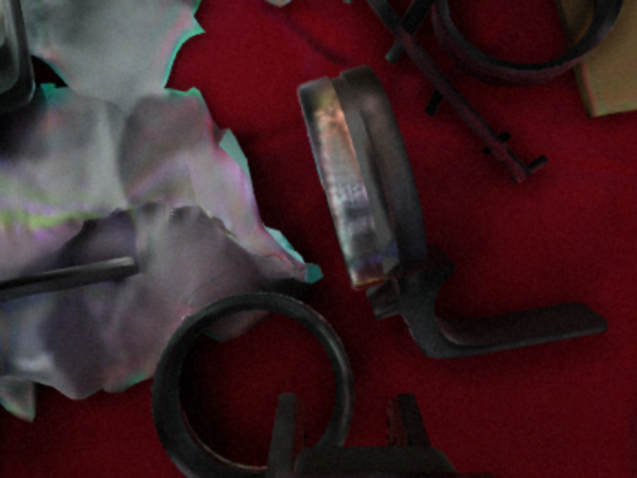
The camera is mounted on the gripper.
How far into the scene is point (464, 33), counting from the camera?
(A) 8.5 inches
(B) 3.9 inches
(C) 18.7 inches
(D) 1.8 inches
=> A
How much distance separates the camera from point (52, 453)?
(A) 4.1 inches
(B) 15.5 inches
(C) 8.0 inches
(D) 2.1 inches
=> C
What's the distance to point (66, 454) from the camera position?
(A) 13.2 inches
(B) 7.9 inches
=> B
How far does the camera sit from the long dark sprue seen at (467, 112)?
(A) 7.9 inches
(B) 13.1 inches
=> A
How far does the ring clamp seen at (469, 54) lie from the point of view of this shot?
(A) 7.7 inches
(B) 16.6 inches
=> A
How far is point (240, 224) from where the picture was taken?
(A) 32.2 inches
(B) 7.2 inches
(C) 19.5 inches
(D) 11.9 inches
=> B
